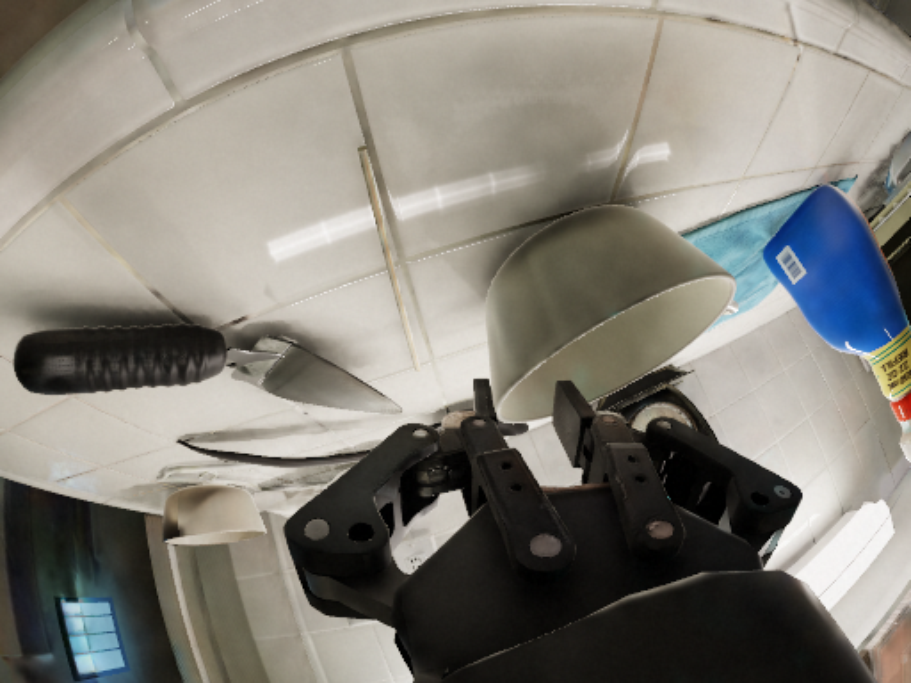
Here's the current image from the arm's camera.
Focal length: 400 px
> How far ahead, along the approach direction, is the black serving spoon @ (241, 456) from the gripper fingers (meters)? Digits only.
0.074
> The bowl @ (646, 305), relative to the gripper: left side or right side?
right
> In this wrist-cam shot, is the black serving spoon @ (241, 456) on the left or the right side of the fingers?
left
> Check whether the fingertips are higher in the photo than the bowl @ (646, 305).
nope
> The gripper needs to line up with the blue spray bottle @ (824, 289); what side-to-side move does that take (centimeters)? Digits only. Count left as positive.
-29.4
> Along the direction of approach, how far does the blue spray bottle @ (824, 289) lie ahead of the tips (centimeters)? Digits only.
8.4
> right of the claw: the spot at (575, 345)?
yep
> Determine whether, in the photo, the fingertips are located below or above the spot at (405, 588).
above
